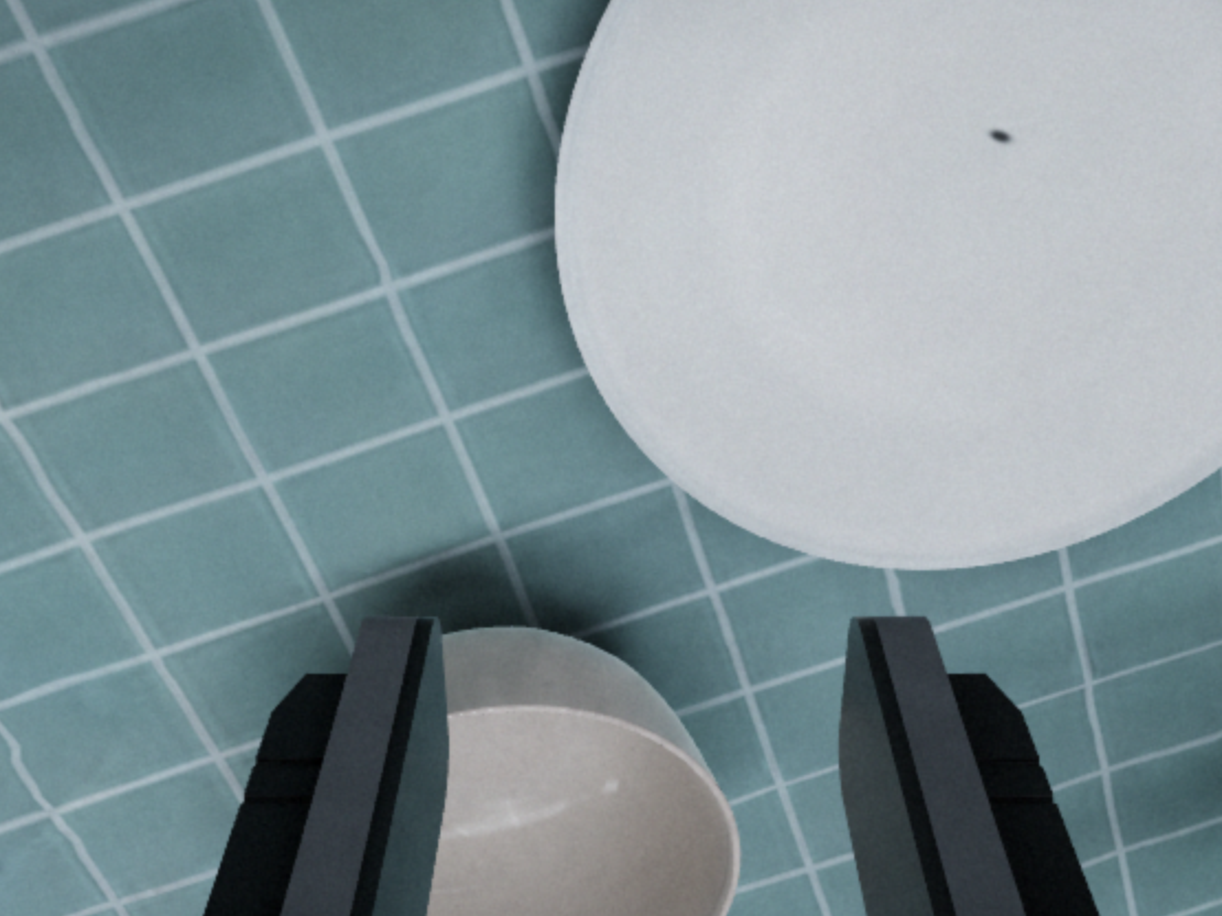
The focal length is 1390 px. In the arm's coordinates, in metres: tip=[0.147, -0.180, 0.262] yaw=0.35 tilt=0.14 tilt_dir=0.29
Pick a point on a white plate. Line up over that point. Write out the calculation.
White plate: at (884, 58)
Going straight down, the gripper lands at: (504, 75)
Gap right in the picture: about 0.083 m
Gap up in the picture: about 0.003 m
Picture right, in the arm's axes = (cos(yaw), sin(yaw)) = (cos(0.35), sin(0.35)) = (0.939, 0.343)
Picture up, in the arm's axes = (-sin(yaw), cos(yaw)) = (-0.343, 0.939)
Move = gap right * picture right + gap up * picture up = 0.083 * (0.939, 0.343) + 0.003 * (-0.343, 0.939) = (0.077, 0.031) m
New position = tip + move = (0.147, -0.180) + (0.077, 0.031) = (0.224, -0.149) m
Length of the move = sqrt(0.077^2 + 0.031^2) = 0.083 m
Already lined up (within 0.02 m)? 0.083 >= 0.02, so no
